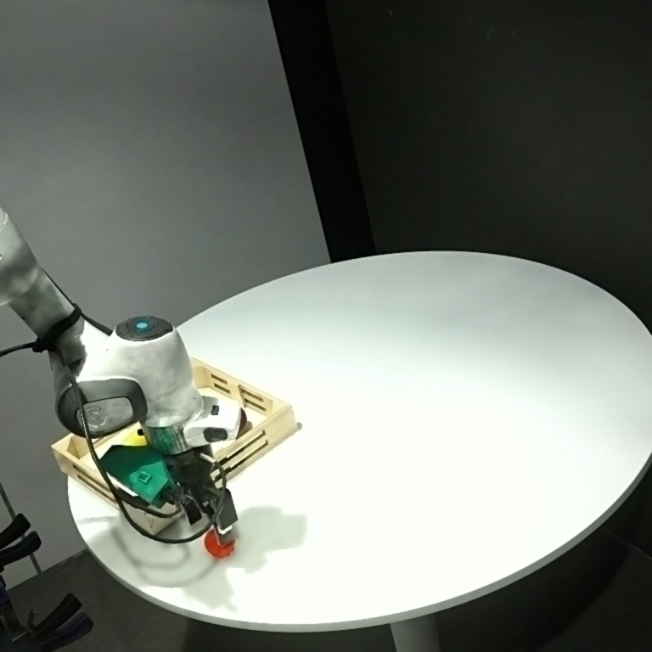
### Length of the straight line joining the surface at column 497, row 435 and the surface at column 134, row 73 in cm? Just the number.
125

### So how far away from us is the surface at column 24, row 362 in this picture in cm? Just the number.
258

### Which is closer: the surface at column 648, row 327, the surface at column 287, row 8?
surface at column 648, row 327

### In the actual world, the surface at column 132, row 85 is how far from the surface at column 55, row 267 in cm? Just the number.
45

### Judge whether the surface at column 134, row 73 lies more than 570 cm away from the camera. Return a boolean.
false

